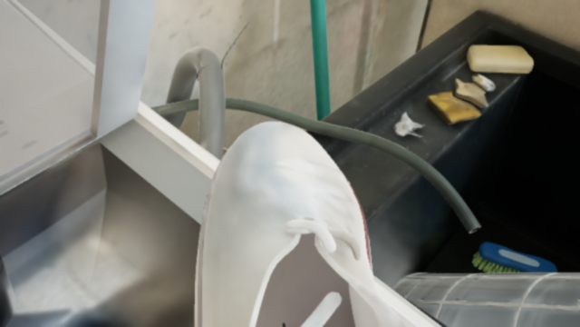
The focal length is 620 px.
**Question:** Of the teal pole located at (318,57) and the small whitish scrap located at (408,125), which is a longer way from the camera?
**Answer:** The teal pole

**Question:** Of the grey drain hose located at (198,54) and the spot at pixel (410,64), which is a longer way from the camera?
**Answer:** The spot at pixel (410,64)

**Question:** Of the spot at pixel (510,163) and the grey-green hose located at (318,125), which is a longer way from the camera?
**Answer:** The spot at pixel (510,163)

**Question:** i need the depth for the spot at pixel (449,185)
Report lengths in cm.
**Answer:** 59.2cm

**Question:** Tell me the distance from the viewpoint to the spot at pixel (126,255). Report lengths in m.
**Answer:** 0.421m

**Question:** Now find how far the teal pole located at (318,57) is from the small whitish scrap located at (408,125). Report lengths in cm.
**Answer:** 26.7cm

